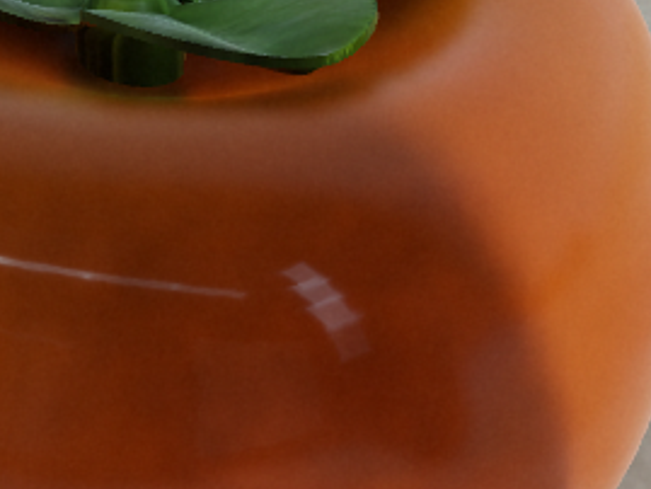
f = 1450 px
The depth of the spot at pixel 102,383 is 7.6 cm.
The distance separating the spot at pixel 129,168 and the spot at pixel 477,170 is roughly 2.0 cm.
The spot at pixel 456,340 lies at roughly 8.2 cm from the camera.
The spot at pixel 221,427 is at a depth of 7.8 cm.
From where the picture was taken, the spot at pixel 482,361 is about 8.4 cm away.
